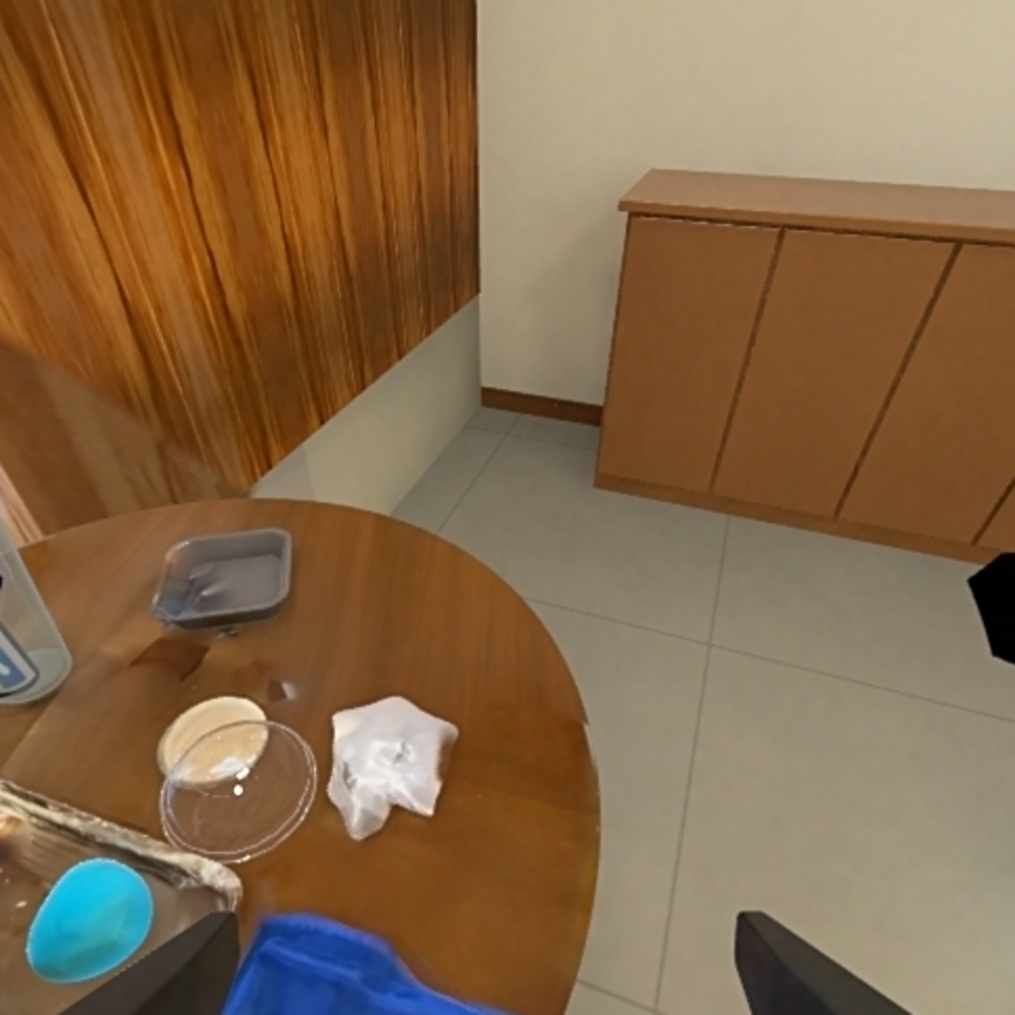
Q1. Grasp planning: width of the grey plastic container? Answer in cm. Just the number.
A1. 10.6

Q2. How far back from the lens is the white plastic bag? Answer in cm. Just the number.
A2. 41.0

